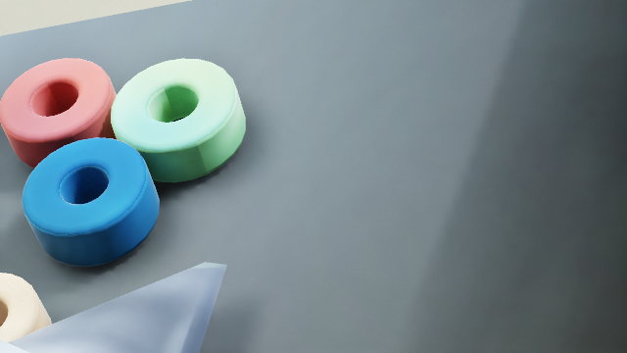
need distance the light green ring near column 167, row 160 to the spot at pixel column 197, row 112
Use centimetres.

Approximately 1.6cm.

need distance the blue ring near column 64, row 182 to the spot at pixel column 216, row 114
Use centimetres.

Approximately 4.7cm.

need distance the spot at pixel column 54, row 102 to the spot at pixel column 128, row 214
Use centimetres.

Approximately 6.4cm.

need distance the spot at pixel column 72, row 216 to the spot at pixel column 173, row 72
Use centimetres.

Approximately 5.8cm.

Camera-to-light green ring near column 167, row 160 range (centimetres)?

Approximately 36.0cm.

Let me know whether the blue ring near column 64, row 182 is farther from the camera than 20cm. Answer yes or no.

Yes.

